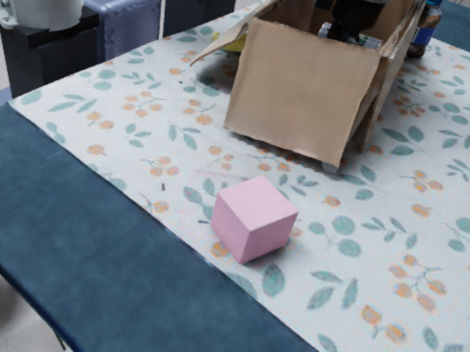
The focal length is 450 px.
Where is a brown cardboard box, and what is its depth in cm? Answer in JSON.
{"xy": [294, 75], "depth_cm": 64.7}
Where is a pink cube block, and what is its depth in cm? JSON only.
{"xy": [242, 215], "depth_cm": 50.3}
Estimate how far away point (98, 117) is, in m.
0.711
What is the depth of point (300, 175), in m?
0.659
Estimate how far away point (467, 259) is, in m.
0.573
